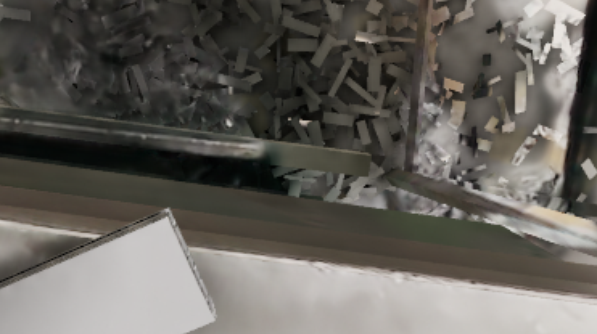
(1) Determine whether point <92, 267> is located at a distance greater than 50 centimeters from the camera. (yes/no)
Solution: No
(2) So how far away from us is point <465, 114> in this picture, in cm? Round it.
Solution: 102 centimeters
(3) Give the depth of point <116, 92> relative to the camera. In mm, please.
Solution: 943 millimeters
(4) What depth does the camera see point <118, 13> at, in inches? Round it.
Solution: 36 inches
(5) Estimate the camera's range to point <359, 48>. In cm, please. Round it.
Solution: 98 centimeters
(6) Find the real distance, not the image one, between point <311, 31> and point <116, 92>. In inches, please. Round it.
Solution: 11 inches
